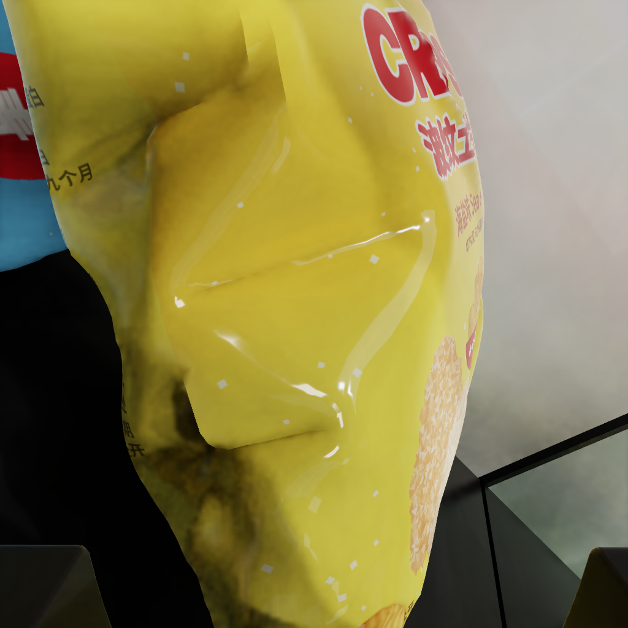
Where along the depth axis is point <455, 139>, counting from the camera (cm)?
15.1 cm

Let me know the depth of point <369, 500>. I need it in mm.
118 mm

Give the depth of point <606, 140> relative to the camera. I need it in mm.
271 mm

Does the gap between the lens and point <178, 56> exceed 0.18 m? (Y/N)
N

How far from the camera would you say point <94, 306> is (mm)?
214 mm

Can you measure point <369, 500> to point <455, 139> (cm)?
9.3 cm

